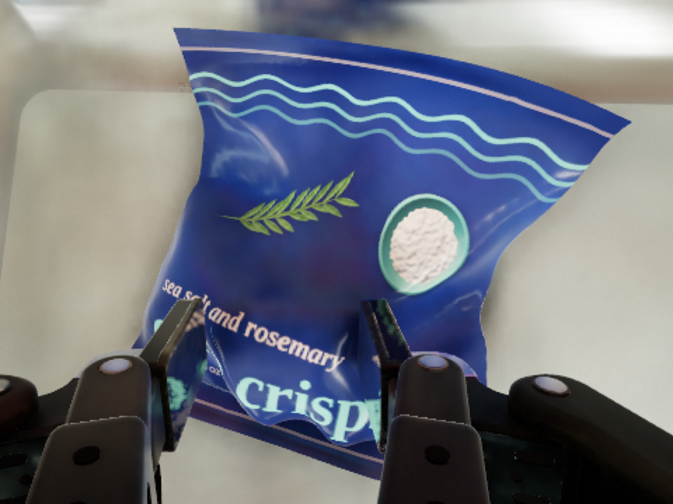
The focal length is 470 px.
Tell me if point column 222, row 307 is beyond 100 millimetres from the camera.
Yes.
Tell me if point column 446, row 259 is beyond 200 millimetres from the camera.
No.
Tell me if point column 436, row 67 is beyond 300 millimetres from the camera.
No.
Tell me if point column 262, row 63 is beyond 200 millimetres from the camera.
No.
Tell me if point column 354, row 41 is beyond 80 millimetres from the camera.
Yes.
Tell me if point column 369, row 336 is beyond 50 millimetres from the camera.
Yes.
